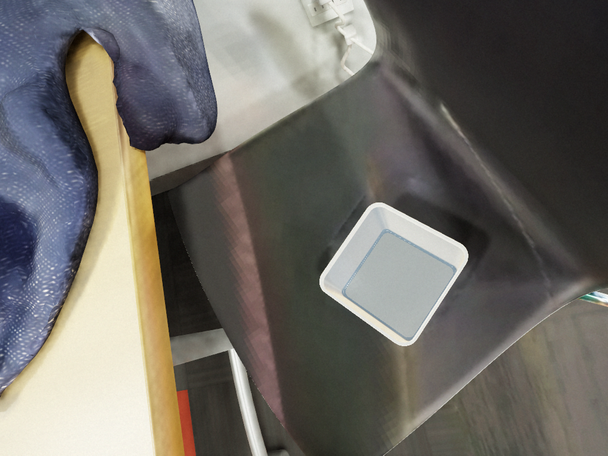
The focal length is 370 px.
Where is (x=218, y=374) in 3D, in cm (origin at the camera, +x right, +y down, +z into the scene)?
(-23.8, 40.8, 103.4)

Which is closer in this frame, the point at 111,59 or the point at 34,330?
the point at 34,330

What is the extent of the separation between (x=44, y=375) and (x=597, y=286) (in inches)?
20.23

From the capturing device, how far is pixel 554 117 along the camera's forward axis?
0.309 m

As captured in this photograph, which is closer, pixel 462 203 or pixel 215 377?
pixel 462 203

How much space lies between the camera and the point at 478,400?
0.827m

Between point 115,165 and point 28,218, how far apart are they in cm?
7.1

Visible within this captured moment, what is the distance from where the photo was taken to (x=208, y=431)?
3.333 ft

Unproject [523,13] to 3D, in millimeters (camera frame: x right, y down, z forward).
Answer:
(162, -158, 275)

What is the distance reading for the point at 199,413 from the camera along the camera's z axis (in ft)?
3.389

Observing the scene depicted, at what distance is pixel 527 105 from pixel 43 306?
0.422 meters

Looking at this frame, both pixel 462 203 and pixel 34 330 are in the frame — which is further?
pixel 462 203

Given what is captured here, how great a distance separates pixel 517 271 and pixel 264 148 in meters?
0.375

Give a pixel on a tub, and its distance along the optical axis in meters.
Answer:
(412, 271), 0.500 meters

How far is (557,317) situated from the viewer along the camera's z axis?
31.71 inches

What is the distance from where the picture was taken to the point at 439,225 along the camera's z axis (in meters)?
0.509

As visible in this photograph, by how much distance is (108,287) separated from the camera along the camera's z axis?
27.5cm

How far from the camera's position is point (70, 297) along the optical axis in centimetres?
28.5
